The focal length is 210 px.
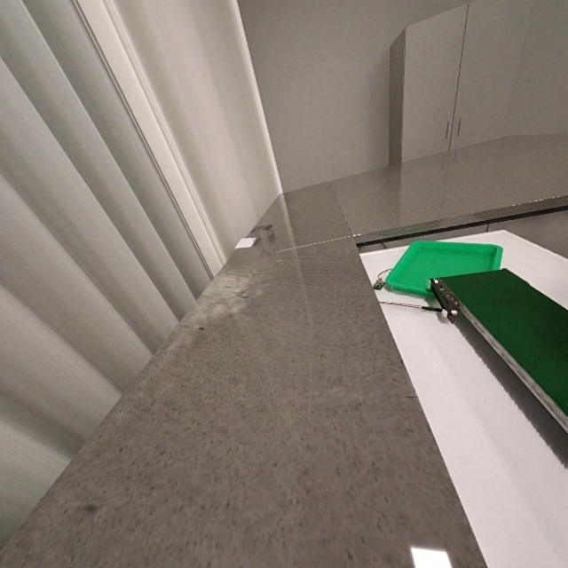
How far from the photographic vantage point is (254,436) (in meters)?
0.323

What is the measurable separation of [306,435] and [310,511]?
7.7 centimetres

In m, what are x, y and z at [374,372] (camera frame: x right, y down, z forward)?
(0.152, 0.149, 0.360)

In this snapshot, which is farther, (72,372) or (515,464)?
(72,372)

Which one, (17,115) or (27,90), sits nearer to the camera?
(17,115)

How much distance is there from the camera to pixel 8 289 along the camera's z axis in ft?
1.163

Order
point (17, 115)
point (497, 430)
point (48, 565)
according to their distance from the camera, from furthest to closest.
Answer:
point (17, 115), point (497, 430), point (48, 565)

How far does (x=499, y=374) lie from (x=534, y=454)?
13.0 centimetres

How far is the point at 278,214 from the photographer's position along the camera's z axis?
4.928 feet

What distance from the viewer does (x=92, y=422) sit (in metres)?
0.440

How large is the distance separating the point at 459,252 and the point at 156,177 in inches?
40.64

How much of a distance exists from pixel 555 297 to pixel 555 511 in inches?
18.26

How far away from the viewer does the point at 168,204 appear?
0.704 m

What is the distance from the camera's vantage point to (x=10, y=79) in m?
0.372

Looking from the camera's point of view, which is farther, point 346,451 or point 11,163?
point 11,163

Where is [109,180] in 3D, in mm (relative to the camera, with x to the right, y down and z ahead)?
(-439, -261, 537)

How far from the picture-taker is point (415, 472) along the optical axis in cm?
24.7

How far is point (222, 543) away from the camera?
0.780 feet

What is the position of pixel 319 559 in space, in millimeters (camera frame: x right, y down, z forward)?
(35, 275, 212)

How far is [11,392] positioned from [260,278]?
22.81 inches

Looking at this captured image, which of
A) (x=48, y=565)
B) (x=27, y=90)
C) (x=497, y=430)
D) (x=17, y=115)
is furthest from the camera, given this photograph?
(x=27, y=90)

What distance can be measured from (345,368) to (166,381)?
0.377 metres

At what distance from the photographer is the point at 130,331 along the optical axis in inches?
20.60
